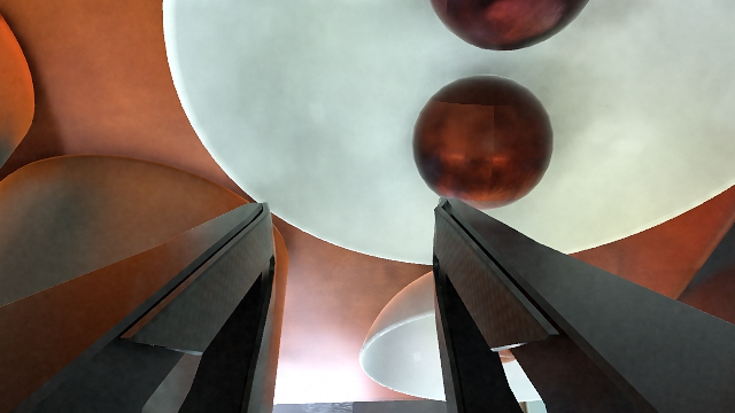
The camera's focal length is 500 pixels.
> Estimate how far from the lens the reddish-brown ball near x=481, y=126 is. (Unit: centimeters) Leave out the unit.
14.9
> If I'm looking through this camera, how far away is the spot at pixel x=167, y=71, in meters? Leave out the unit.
0.194
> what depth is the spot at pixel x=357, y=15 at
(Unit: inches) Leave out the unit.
6.4
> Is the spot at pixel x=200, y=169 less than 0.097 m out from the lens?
nope
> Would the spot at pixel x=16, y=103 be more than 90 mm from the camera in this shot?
yep
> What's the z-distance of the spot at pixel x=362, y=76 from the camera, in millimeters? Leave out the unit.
180
